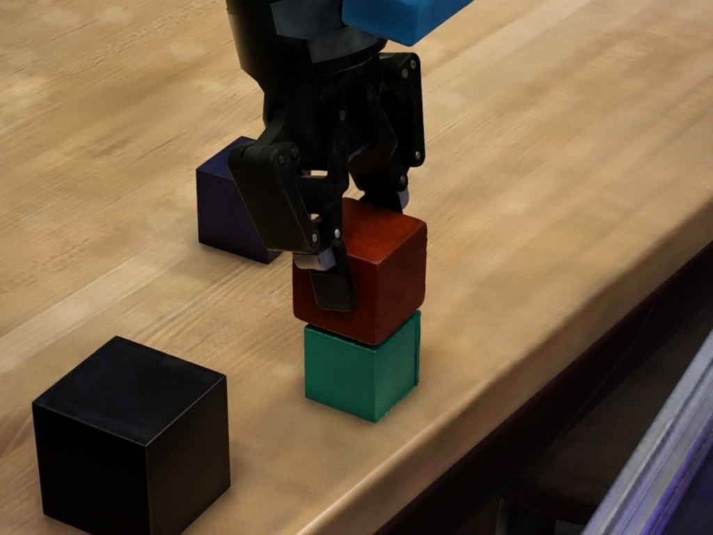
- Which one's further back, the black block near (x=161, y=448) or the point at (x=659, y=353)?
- The more distant is the point at (x=659, y=353).
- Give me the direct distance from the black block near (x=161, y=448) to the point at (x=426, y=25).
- It comes to 227 mm.
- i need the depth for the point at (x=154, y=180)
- About 1232 mm.
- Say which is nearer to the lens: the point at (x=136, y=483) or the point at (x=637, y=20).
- Closer: the point at (x=136, y=483)
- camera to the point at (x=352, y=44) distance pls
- Close to 920 mm.
